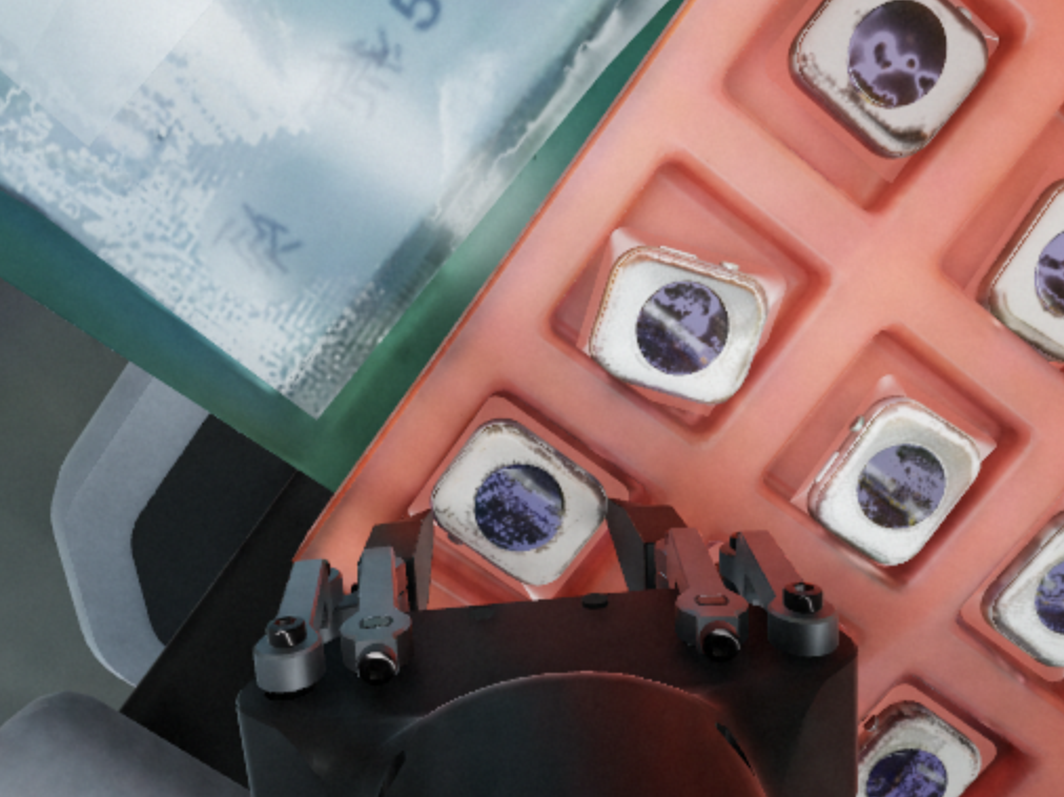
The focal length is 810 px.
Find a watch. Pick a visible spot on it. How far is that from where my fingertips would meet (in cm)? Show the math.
Where the fingertips would meet: at (519, 513), depth ~ 23.7 cm
Watch: at (539, 520), depth ~ 22.8 cm
Forward = object depth - fingertip depth = 22.8 - 23.7 = -0.9 cm
Right of the fingertips ~ 0.6 cm
Down from the fingertips ~ 0.1 cm
Total distance = sqrt(forward**2 + right**2 + down**2) = sqrt((-0.9)**2 + 0.6**2 + 0.1**2) = 1.1 cm
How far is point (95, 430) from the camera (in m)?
0.751
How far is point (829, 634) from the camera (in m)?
0.117
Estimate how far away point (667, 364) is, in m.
0.223
